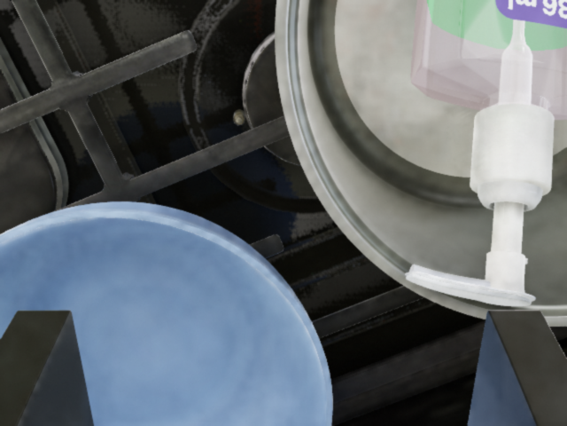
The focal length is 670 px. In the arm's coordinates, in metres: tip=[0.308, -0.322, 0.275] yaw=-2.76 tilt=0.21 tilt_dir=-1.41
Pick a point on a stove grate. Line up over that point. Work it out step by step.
Stove grate: at (76, 91)
Spot straight below the gripper: (259, 98)
Gap right in the picture ≈ -0.081 m
Gap up in the picture ≈ 0.009 m
Picture right, in the arm's axes = (cos(yaw), sin(yaw)) = (cos(-2.76), sin(-2.76)) = (-0.928, -0.372)
Picture up, in the arm's axes = (-sin(yaw), cos(yaw)) = (0.372, -0.928)
Move = gap right × picture right + gap up × picture up = -0.081 × (-0.928, -0.372) + 0.009 × (0.372, -0.928) = (0.079, 0.022) m
Target = tip + move = (0.308, -0.322) + (0.079, 0.022) = (0.387, -0.300) m
Distance to move = √(0.079² + 0.022²) = 0.082 m
Lined up before the move (within 0.02 m)? 0.082 ≥ 0.02, so no
